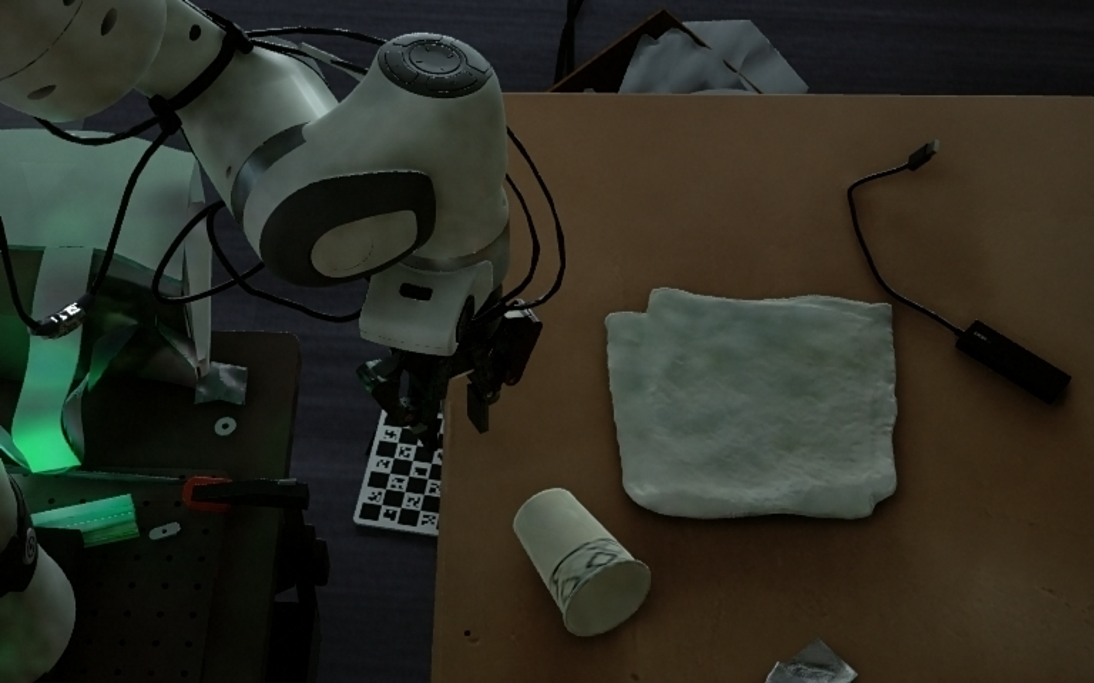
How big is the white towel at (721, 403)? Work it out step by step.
True size ≈ 22.5 cm
Opposite edges: (612, 403), (897, 403)
Size in the image = 897 - 612 = 285 px
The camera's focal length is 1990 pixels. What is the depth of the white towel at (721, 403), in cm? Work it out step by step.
Distance from the camera = focal length · true size / size in the image = 1990 · 22.5 / 285 = 157.1 cm
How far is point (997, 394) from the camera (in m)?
1.60
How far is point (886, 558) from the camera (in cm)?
150.9
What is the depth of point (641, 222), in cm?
170.9
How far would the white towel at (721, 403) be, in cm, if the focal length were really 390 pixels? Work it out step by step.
Distance from the camera = focal length · true size / size in the image = 390 · 22.5 / 285 = 30.8 cm
